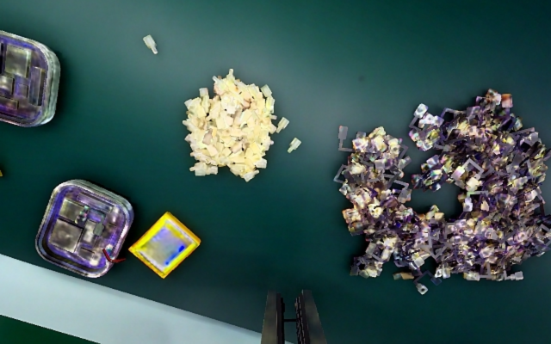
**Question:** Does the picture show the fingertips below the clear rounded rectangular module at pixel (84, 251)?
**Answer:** Yes

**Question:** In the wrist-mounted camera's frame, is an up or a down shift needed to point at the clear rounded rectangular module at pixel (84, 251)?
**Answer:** Up

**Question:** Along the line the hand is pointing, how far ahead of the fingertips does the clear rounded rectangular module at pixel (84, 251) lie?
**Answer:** Roughly 0.02 meters

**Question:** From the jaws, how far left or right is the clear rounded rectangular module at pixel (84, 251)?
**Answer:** Left by 0.11 meters

